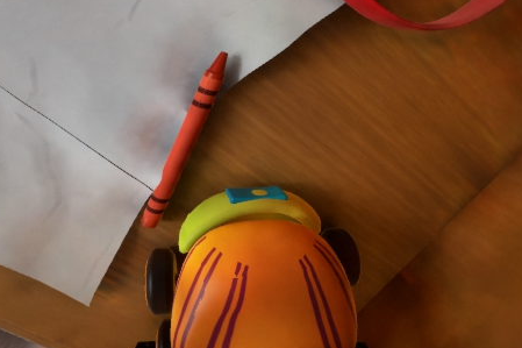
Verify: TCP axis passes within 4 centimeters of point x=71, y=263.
no

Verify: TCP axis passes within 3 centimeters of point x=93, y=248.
no

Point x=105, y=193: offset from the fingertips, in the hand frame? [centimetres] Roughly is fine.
6 centimeters to the left / 7 centimeters up / 1 centimeter forward

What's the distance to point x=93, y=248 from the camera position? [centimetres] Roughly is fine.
17 centimeters

